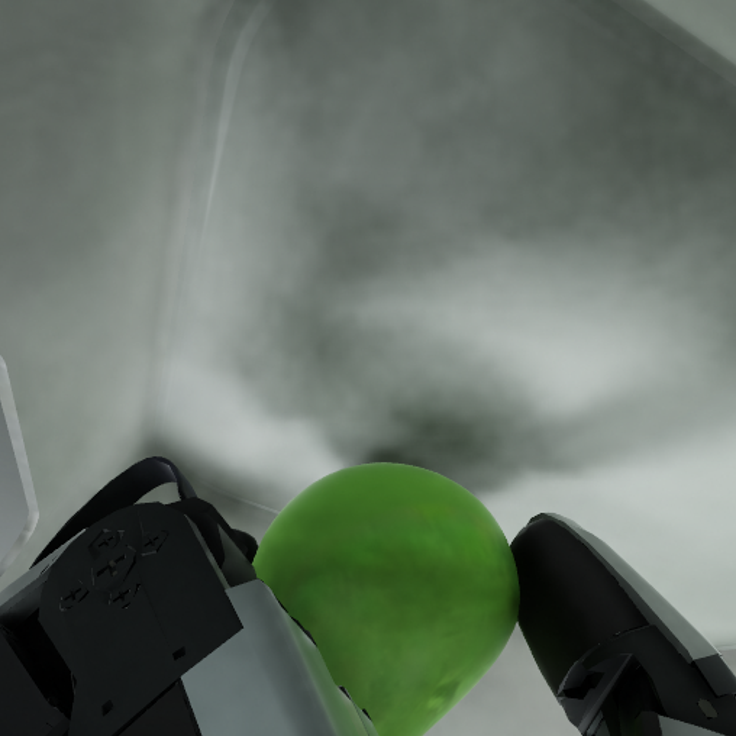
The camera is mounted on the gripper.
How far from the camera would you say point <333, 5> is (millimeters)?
Roughly 77 mm.

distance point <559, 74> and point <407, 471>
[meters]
0.09 m

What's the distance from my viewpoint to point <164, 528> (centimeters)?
5 cm.

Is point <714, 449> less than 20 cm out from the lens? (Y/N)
Y

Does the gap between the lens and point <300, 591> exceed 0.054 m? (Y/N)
Y

